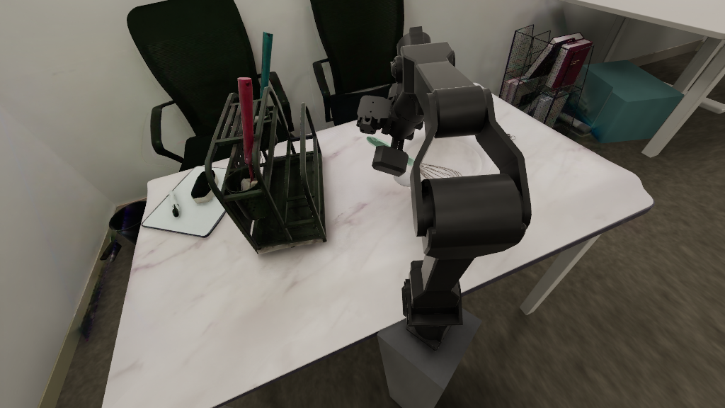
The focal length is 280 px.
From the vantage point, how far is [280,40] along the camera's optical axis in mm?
1491

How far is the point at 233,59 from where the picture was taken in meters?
1.358

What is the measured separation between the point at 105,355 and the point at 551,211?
1.831 m

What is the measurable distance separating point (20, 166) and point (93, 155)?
309mm

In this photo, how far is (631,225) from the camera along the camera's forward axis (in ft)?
4.642

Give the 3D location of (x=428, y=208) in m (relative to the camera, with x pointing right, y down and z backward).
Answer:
(0.050, 0.003, -0.213)

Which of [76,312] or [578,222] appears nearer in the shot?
[578,222]

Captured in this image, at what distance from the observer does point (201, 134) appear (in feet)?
5.082

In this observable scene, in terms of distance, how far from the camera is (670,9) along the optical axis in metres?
1.312

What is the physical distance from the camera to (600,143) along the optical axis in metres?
1.843

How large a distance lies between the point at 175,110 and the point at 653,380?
243.3 centimetres

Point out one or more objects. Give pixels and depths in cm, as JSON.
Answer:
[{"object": "red handled utensil", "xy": [247, 98], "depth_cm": 50.1}, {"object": "teal handled utensil", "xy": [266, 59], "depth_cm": 69.7}, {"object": "dark green dish rack", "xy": [290, 212], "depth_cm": 74.7}]

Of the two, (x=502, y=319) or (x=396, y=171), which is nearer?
(x=396, y=171)

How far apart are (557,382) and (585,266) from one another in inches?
21.82

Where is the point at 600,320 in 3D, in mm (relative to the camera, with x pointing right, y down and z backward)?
(962, 471, -1142)

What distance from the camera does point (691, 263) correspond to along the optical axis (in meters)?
1.257

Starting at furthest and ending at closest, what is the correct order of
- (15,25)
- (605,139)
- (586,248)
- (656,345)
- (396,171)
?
(605,139) > (15,25) > (656,345) > (586,248) > (396,171)

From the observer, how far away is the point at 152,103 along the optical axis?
1.512 metres
